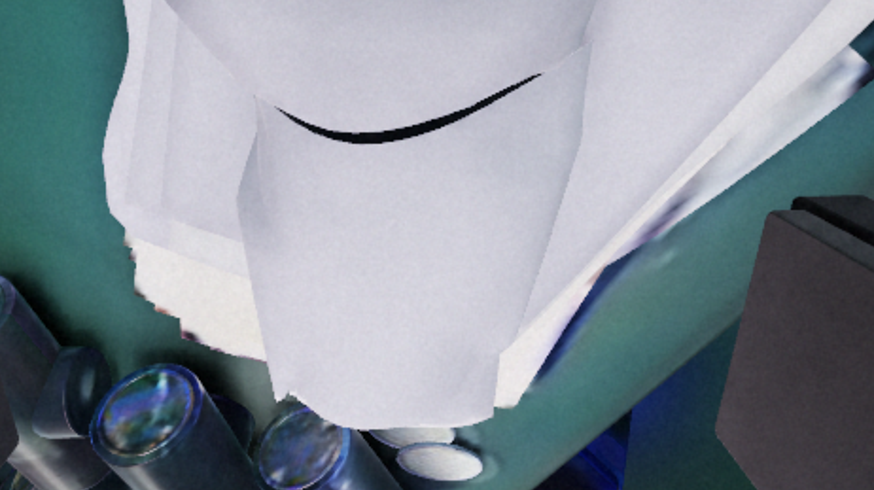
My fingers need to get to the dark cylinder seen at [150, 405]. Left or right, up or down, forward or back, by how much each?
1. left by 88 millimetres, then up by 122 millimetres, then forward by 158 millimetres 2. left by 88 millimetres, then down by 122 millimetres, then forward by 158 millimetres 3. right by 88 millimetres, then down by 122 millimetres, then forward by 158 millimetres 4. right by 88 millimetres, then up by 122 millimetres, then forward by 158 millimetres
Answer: 2.
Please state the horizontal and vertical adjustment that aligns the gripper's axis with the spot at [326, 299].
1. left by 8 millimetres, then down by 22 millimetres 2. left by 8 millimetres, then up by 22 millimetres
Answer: 1.
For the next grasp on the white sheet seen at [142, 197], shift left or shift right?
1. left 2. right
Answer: 1.
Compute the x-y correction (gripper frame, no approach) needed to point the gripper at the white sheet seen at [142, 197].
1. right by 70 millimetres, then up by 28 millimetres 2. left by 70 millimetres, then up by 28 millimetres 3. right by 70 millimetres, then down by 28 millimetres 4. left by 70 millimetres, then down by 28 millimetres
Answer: 4.
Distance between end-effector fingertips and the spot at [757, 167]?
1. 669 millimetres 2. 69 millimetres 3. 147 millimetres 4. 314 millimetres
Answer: 3.
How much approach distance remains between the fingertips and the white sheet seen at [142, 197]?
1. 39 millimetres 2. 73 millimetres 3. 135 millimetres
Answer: 3.
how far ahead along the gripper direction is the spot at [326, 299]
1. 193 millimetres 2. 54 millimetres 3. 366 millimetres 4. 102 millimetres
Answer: 2.
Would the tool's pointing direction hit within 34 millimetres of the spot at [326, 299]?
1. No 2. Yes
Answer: 2.
